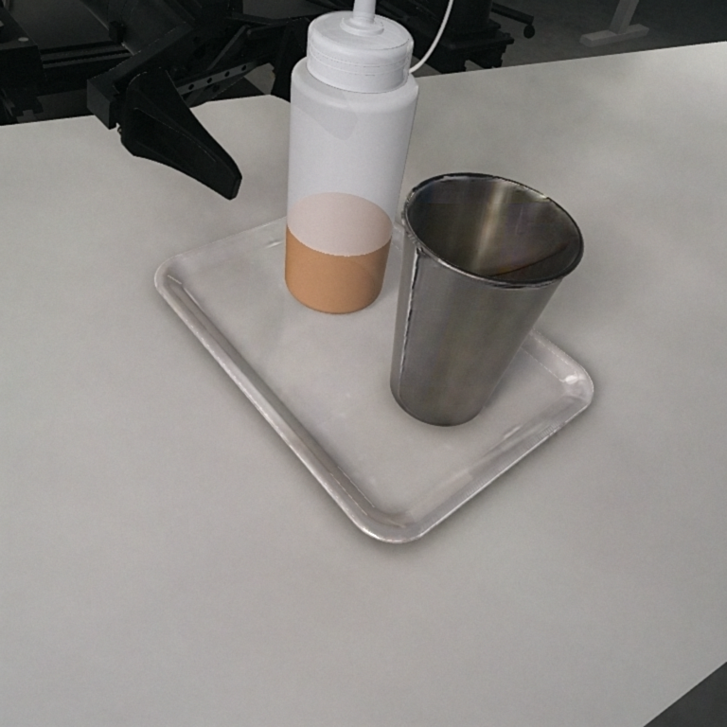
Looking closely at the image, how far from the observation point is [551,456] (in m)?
0.36

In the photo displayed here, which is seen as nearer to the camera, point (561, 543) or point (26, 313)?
point (561, 543)

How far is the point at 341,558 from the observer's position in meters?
0.30

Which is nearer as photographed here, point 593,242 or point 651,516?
point 651,516

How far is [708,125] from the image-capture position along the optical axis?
70.4 centimetres

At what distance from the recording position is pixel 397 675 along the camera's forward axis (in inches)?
10.46

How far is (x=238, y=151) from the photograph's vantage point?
53.8 centimetres

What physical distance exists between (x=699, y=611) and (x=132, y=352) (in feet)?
1.13

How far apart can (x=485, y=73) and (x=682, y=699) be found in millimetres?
1017

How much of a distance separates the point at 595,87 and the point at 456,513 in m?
0.64

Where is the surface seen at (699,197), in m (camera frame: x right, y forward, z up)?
(0.328, 0.586, 0.162)

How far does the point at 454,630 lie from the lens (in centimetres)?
28.2

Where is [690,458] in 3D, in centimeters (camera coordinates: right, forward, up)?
(20.1, 36.8, -5.8)

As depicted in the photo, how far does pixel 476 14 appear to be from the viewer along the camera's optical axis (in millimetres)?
779

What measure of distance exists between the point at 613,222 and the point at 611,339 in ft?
0.52

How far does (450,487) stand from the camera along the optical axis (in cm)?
32.3

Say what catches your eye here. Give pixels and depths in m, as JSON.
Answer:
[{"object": "steel cup", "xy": [470, 302], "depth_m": 0.269}, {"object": "squeeze bottle", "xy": [360, 168], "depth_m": 0.323}]

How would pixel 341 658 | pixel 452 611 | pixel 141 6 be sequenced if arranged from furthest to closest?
pixel 141 6 → pixel 452 611 → pixel 341 658
